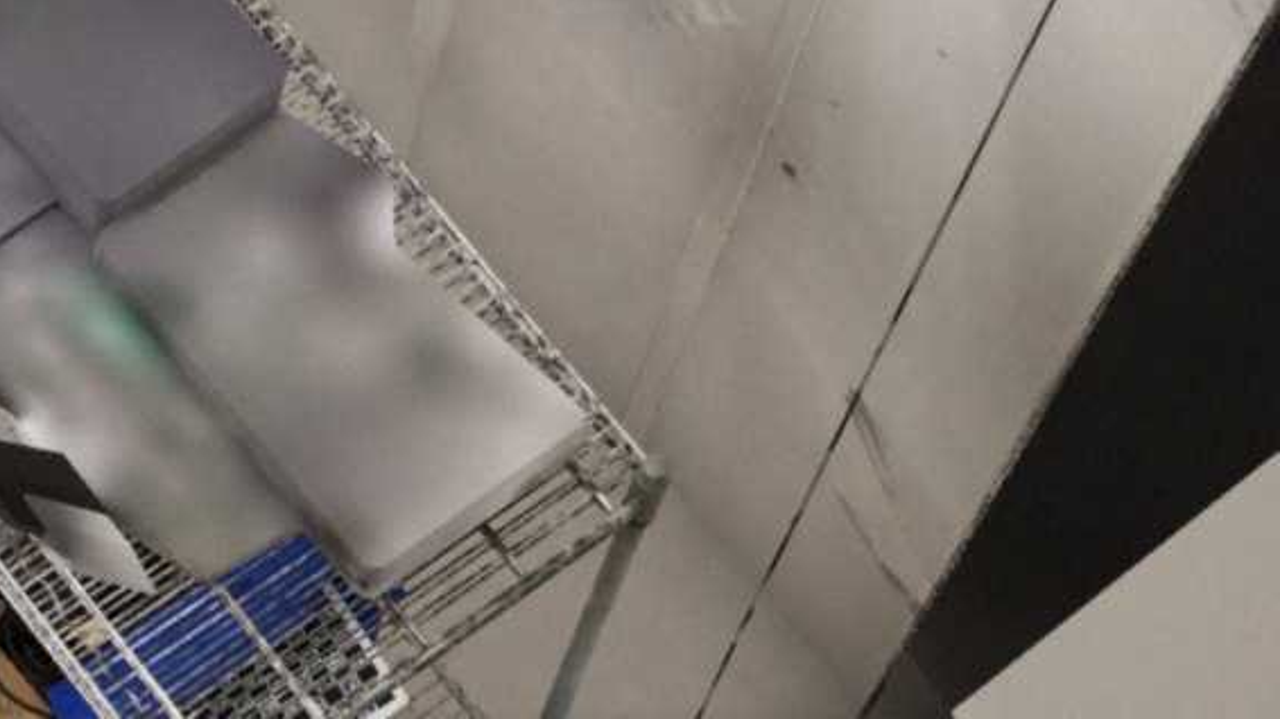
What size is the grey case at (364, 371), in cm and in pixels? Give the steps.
Real span: about 41.0 cm
Edges: (201, 164), (483, 521)
Span in pixels = sqrt((483 - 201)^2 + (521 - 164)^2) = 455 px
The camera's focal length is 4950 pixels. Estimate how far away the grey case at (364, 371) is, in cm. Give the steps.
Distance = focal length * real span / span in pixels = 4950 * 41.0 / 455 = 446.0 cm
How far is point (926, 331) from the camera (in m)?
5.220
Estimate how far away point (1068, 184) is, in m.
4.782
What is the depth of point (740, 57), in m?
5.225
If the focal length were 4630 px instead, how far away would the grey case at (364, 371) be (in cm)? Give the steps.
Distance = focal length * real span / span in pixels = 4630 * 41.0 / 455 = 417.2 cm
